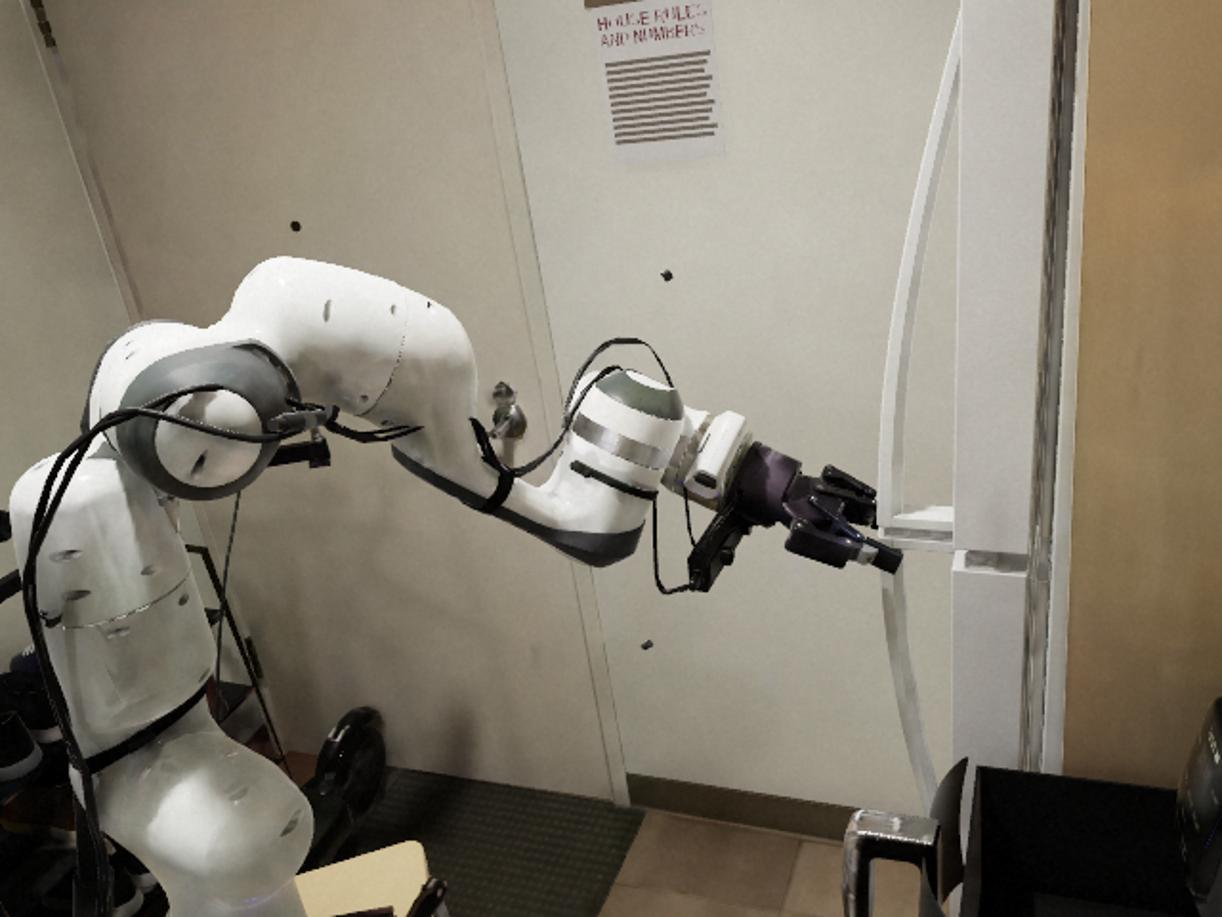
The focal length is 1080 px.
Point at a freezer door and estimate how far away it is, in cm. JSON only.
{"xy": [995, 327], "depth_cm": 86.6}
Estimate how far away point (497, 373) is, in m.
2.061
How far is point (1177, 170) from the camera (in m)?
0.749
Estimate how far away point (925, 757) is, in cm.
112.5
